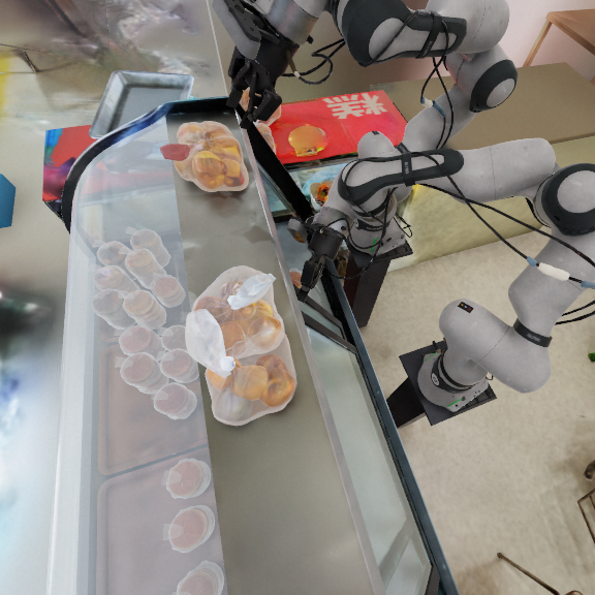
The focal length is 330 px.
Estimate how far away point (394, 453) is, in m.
0.948
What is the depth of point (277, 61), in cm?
56.4
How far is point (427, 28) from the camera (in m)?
0.539
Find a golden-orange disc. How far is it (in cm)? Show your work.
Position in the image: (312, 135)
Edges: (289, 143), (328, 136)
Apparent size = sqrt((328 - 289)^2 + (143 - 136)^2) = 40 px
Real size ≈ 15.9 cm
Depth = focal length * real size / apparent size = 330 * 15.9 / 40 = 131.2 cm
